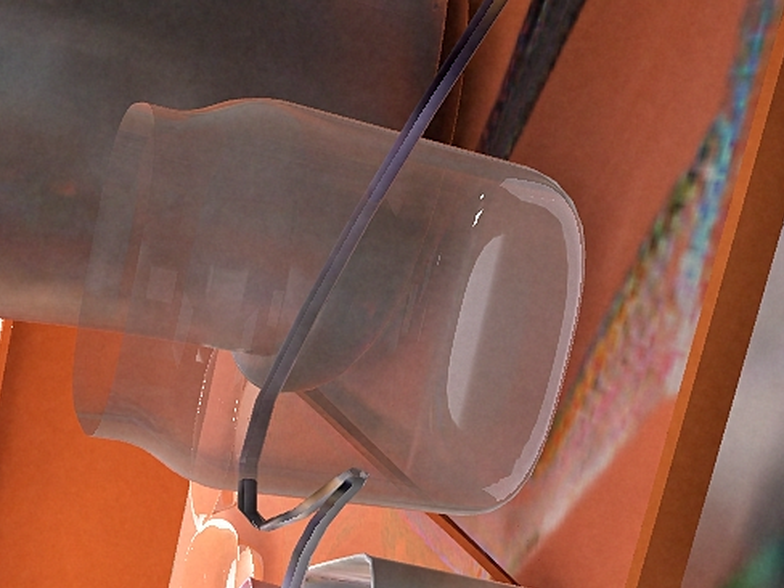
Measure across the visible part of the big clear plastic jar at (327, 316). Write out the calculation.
Physical span: about 15.1 cm
Endpoints: (291, 497), (366, 123)
Span in the image = sqrt((366 - 291)^2 + (497 - 123)^2) = 381 px
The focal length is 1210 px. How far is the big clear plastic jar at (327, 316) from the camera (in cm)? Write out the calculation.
Distance = focal length * physical span / span in the image = 1210 * 15.1 / 381 = 48.0 cm
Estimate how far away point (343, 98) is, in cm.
60.3
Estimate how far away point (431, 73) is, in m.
0.615
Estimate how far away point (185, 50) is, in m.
0.572
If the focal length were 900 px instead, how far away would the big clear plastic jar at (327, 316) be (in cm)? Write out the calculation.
Distance = focal length * physical span / span in the image = 900 * 15.1 / 381 = 35.7 cm
